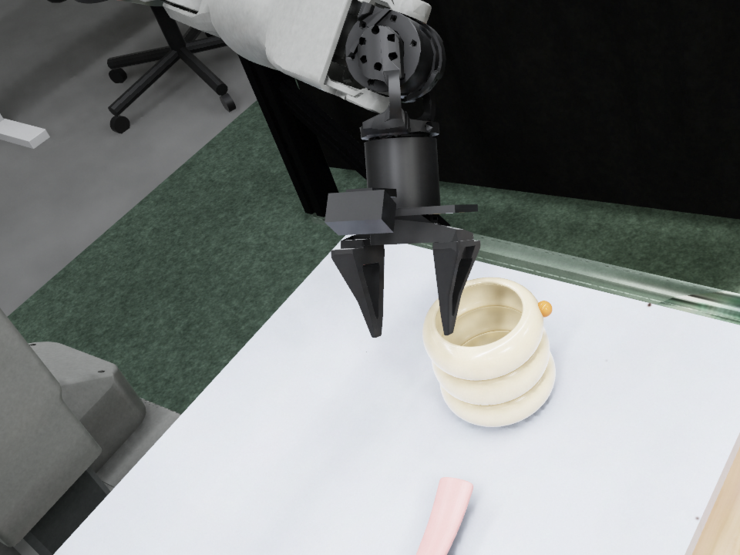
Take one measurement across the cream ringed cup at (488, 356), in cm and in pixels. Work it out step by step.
Actual size ~ 12.9 cm
Endpoints: (485, 277), (492, 427)
Size in pixels = sqrt((492 - 485)**2 + (427 - 277)**2) = 150 px
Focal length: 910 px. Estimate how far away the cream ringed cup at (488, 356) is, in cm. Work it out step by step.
Depth = focal length * actual size / size in pixels = 910 * 12.9 / 150 = 78.3 cm
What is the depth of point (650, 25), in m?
1.621
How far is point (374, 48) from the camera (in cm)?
67.4
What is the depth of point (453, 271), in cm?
68.5
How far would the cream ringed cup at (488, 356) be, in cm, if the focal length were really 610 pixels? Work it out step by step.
Depth = focal length * actual size / size in pixels = 610 * 12.9 / 150 = 52.5 cm
